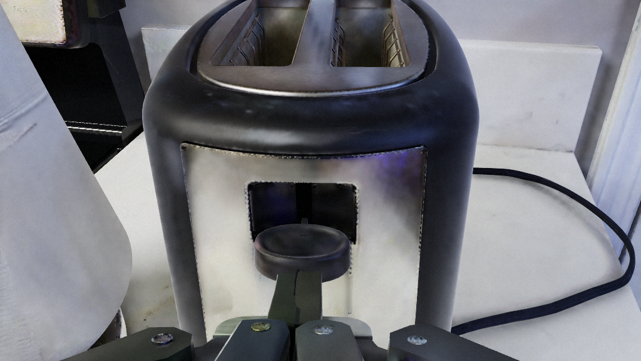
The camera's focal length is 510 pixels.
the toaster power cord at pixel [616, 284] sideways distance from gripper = right by 8.6 inches
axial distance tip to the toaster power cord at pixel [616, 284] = 8.2 inches
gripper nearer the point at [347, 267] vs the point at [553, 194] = the point at [347, 267]
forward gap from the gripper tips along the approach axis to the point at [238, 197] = 1.8 inches
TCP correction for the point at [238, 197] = left by 1.0 inches and up by 0.9 inches
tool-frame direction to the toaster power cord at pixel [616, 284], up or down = down
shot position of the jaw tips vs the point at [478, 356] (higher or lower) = higher
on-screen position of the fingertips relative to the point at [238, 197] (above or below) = below
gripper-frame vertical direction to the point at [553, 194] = down
